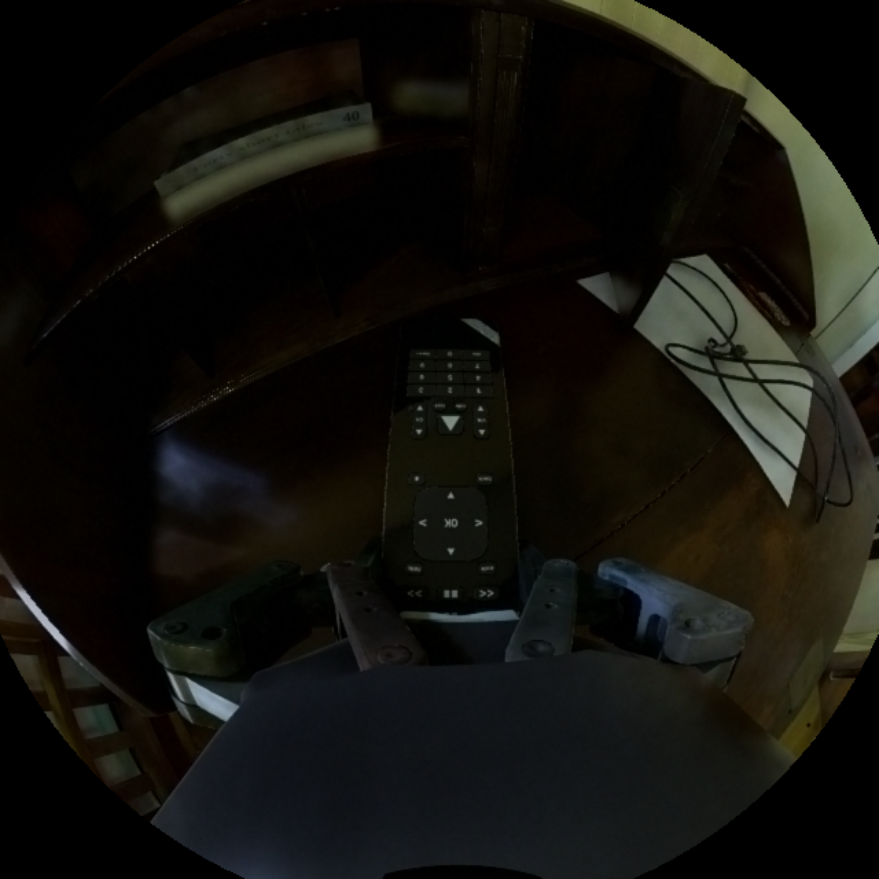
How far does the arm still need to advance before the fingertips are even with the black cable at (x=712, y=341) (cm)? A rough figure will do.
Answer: 7 cm.
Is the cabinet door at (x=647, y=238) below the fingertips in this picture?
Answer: No.
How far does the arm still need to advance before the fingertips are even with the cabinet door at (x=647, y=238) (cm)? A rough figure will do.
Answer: 4 cm.
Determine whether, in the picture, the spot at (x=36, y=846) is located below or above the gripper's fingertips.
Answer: Below.
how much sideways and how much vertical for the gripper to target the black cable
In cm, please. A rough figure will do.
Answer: Right 25 cm and up 15 cm.
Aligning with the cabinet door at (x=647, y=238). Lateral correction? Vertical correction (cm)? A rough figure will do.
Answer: Right 16 cm and up 22 cm.
